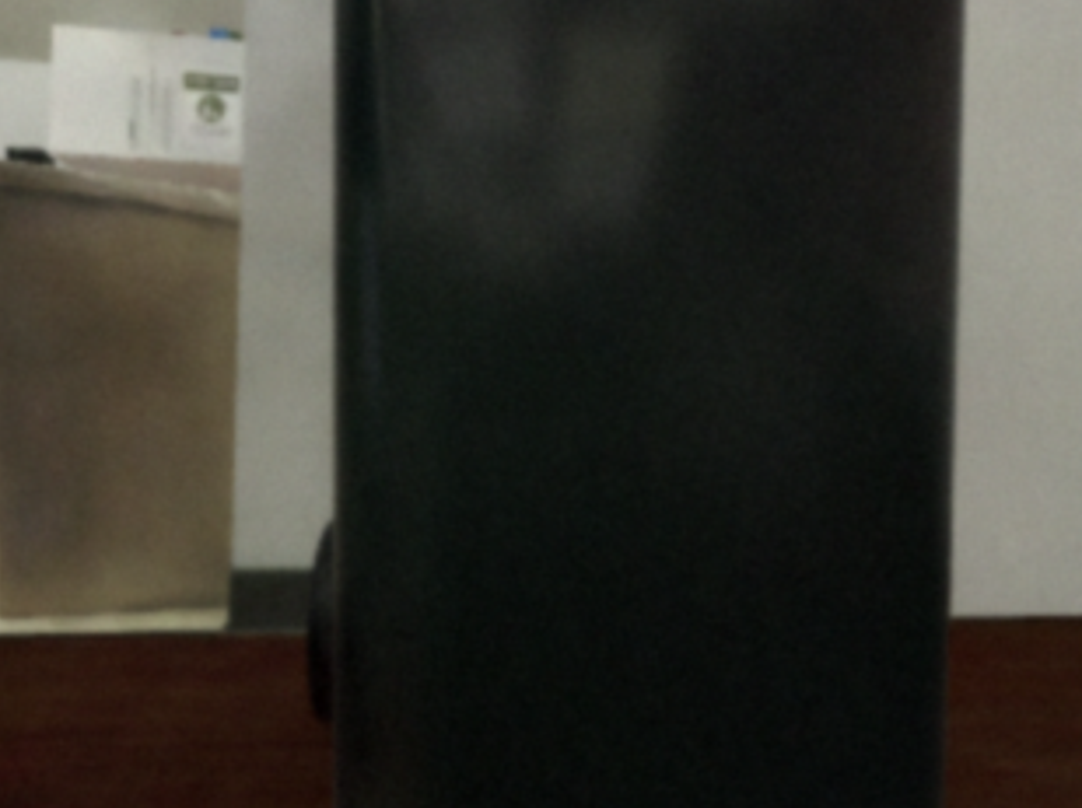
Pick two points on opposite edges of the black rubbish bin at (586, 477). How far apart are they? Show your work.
Real size: about 34.8 cm
Edge pixels: (333, 258), (959, 267)
Size in the image = sqrt((959 - 333)^2 + (267 - 258)^2) = 626 px
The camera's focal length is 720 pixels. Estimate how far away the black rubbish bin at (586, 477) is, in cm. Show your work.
Distance from the camera = focal length * real size / size in the image = 720 * 34.8 / 626 = 40.0 cm
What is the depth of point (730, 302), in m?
0.393
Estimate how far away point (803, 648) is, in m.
0.396
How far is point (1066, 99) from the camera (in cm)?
121.2
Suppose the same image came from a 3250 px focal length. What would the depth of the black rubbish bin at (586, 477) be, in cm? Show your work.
Distance from the camera = focal length * real size / size in the image = 3250 * 34.8 / 626 = 180.7 cm
